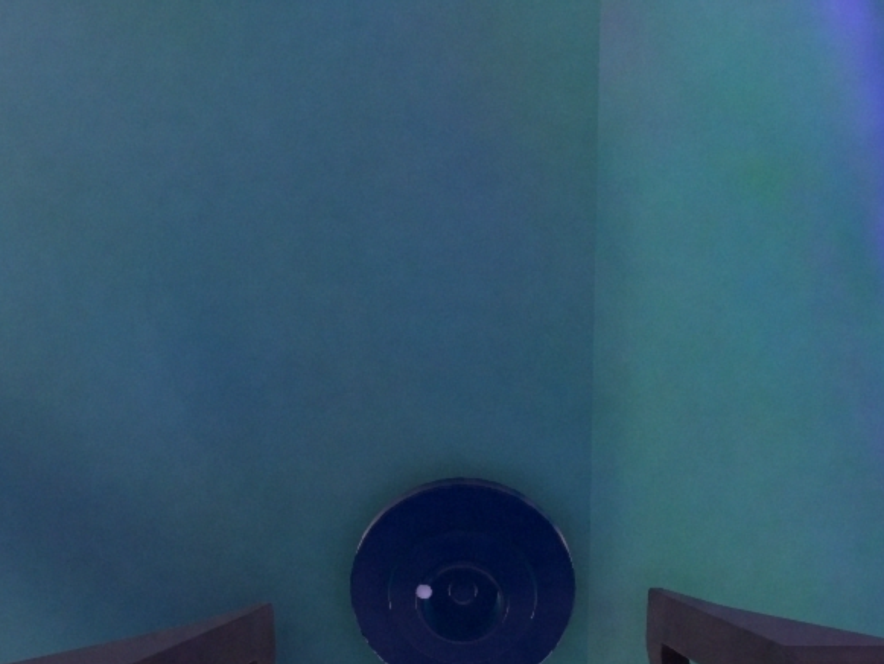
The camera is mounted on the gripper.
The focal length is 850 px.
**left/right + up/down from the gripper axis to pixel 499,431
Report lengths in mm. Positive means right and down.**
(9, -37)

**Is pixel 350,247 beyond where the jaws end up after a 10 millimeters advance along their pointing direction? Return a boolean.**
true

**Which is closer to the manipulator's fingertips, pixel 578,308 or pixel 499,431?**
pixel 499,431

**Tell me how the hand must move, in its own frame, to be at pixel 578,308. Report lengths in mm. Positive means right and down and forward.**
(27, -67, 23)

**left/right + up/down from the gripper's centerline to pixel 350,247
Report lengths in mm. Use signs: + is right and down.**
(-25, -81)

